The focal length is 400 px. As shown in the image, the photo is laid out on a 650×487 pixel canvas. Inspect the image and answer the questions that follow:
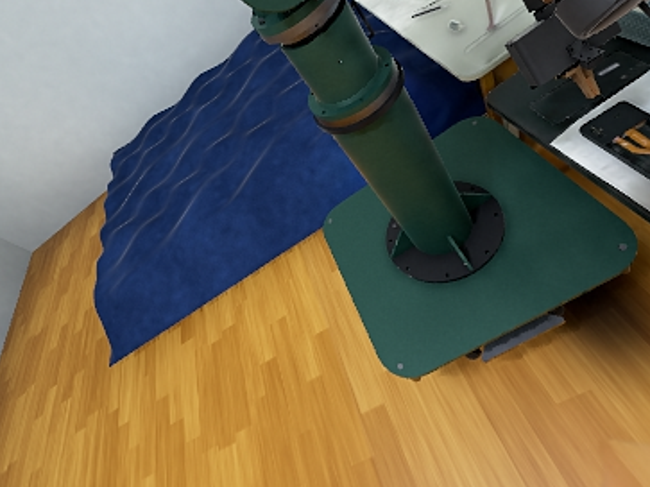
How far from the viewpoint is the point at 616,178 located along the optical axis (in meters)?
0.694

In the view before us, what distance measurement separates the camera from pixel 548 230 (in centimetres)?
79.7

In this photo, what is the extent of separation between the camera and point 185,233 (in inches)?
59.67

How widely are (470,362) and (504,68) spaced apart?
97.4 centimetres

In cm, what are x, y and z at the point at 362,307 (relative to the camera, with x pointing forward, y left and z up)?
(91.4, -7.7, -14.0)

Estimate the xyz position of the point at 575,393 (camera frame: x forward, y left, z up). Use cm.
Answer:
(87.4, -49.5, -29.7)

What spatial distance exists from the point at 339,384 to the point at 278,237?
560 millimetres

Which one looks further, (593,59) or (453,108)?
(453,108)

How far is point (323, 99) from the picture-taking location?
0.555m

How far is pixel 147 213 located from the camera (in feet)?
5.876

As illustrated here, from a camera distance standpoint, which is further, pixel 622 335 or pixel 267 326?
pixel 267 326

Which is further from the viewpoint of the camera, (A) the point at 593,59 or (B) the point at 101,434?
(B) the point at 101,434

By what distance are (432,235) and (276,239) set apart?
750 millimetres

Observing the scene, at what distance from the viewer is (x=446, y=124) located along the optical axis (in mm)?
1306

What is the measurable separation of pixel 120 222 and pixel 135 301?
534 millimetres

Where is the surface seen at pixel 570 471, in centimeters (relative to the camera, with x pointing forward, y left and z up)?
(82.2, -45.1, -42.5)

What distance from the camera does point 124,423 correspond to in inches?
57.86

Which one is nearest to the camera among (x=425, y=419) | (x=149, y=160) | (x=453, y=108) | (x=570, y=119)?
(x=570, y=119)

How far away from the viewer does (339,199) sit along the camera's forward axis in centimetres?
138.6

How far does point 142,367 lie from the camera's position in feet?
5.145

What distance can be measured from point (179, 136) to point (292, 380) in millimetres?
1455

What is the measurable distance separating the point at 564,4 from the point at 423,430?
0.896 meters

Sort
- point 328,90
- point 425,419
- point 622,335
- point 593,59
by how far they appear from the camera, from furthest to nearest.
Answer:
1. point 425,419
2. point 622,335
3. point 593,59
4. point 328,90
